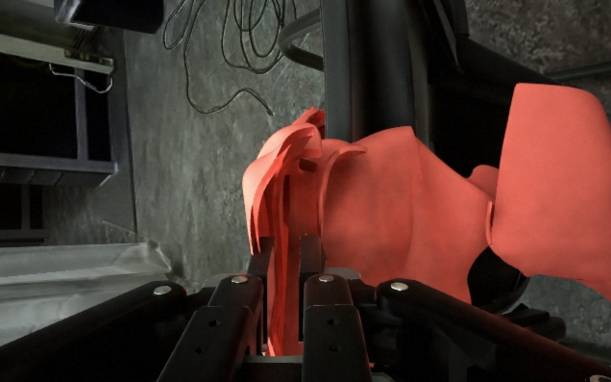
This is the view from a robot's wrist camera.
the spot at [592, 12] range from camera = 102 cm
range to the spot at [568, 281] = 104 cm
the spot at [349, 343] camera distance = 9 cm
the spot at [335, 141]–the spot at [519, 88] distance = 10 cm
